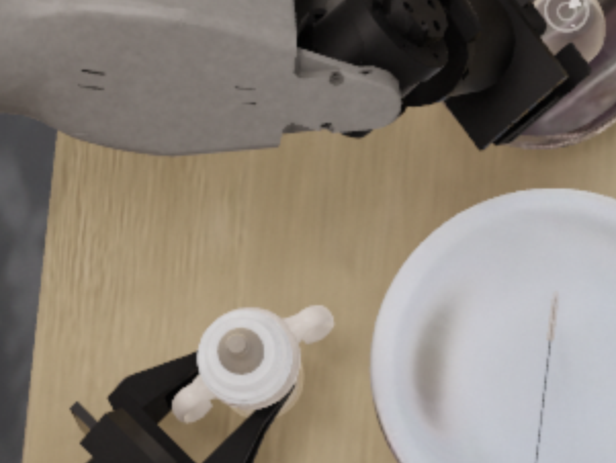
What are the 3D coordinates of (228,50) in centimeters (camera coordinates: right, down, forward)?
(-3.9, -8.8, 151.5)

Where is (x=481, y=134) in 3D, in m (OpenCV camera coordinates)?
(0.094, -0.052, 1.684)

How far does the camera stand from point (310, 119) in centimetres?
154.4

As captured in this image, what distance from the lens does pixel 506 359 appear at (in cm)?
178.0

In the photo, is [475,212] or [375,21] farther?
[475,212]

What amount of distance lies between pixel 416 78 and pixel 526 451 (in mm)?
301

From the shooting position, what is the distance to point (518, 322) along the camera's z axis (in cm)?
178.3

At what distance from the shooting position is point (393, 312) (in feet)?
5.698

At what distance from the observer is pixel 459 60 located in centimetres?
161.3

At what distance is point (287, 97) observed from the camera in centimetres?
153.4

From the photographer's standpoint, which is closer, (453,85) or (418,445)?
(453,85)

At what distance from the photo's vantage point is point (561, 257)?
70.00 inches

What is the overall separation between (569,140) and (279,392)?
230 mm

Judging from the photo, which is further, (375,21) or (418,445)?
(418,445)

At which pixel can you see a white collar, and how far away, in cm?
(211, 371), 168.3 cm

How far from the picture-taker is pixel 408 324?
1.745 metres

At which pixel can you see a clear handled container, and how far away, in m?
(193, 410), 1.748 m

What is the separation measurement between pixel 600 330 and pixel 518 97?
0.176 m

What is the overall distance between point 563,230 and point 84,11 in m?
0.372
